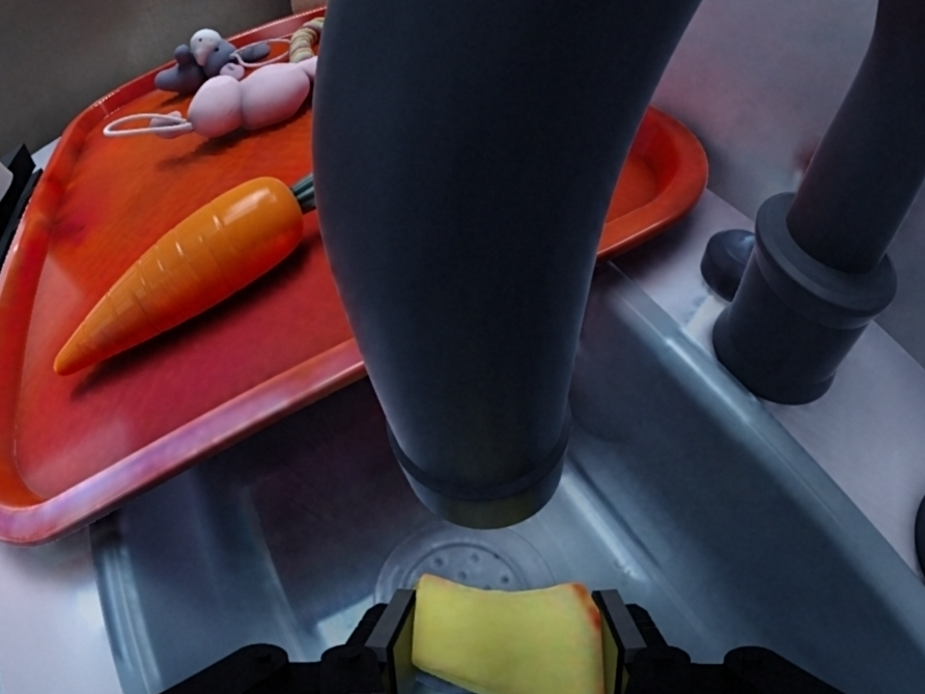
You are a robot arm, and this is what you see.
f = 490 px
I can touch the pink plush toy at column 228, row 104 with my fingertips by moving 5.5 inches to the left, 8.0 inches up and 2.4 inches forward.
With respect to the gripper tips, the lateral displacement of the gray plush toy at column 216, row 52 is 8.3 inches to the left.
To line the gripper up with the gray plush toy at column 216, row 52 in its own frame, it must move 11.6 inches up.
Along the tool axis, the gray plush toy at column 216, row 52 sits beyond the tool tip by 4.7 inches.
